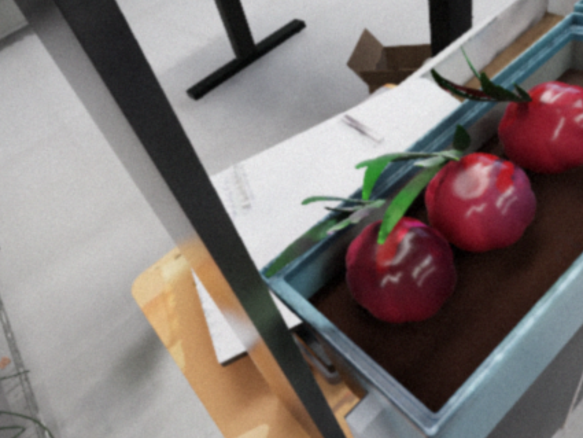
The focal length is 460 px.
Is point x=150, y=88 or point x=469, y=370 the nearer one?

Point x=150, y=88

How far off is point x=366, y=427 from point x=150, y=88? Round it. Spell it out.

Eight inches

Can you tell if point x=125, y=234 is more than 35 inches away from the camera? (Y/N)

Y

